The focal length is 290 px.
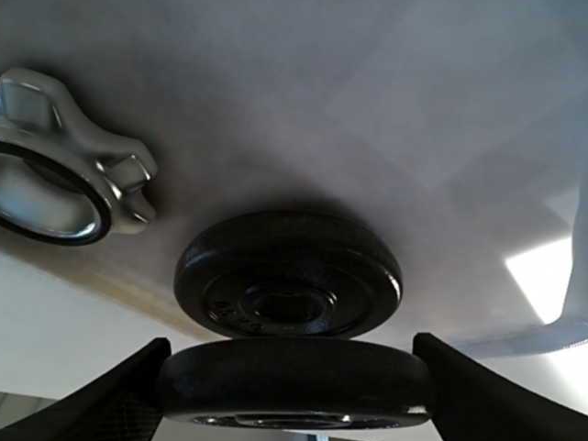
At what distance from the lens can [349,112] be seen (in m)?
0.072

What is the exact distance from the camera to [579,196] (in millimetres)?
93

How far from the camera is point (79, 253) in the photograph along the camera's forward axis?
0.375ft

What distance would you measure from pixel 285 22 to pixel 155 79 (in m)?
0.031

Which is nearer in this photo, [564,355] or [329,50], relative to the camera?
[329,50]

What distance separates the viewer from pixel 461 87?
0.224ft

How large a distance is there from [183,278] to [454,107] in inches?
3.74

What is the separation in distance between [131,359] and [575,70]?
0.453 feet

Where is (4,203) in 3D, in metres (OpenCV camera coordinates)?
(-0.078, -0.004, 0.075)

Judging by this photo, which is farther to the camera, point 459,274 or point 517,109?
point 459,274

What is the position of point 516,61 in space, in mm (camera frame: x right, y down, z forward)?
(46, -33, 64)

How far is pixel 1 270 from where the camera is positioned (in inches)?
5.24

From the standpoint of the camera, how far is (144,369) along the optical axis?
3.53 inches

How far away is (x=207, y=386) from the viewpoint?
68 mm

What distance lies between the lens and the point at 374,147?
0.260 feet

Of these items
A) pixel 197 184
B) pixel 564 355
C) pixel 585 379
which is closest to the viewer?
pixel 197 184

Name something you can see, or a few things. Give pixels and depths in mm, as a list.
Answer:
- black plate [231,395]: 65 mm
- silver nut [52,126]: 63 mm

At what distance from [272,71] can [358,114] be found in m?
0.023
